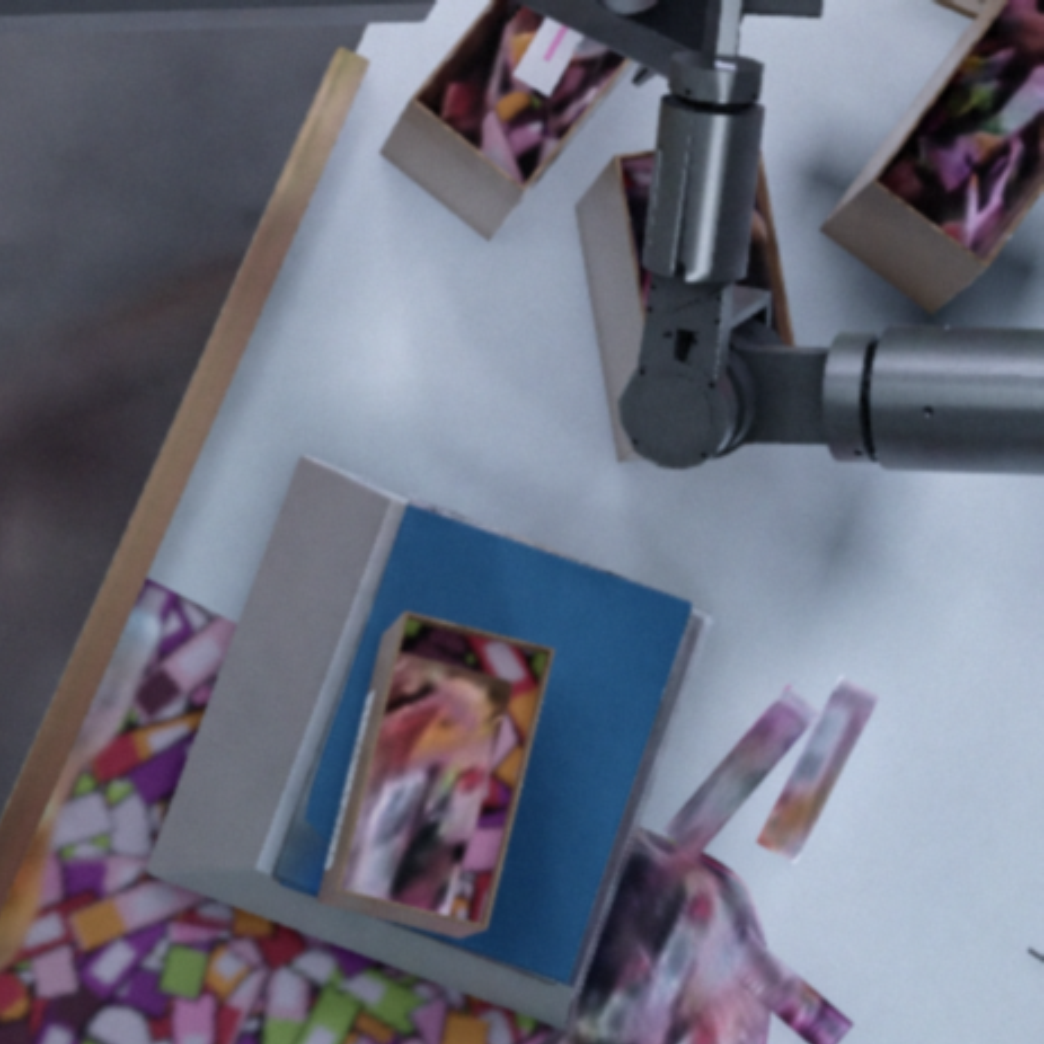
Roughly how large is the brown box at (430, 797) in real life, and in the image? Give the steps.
Actual size ≈ 21.1 cm
Edges: (399, 924), (472, 627)
Apparent size = √((472 − 399)² + (924 − 627)²) = 306 px
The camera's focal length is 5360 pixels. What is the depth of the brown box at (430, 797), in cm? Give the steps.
Distance from the camera = focal length × actual size / apparent size = 5360 × 21.1 / 306 = 369.6 cm
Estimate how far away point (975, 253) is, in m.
3.883
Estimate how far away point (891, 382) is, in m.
3.531
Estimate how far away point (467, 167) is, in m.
3.846
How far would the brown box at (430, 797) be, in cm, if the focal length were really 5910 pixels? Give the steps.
Distance from the camera = focal length × actual size / apparent size = 5910 × 21.1 / 306 = 407.5 cm
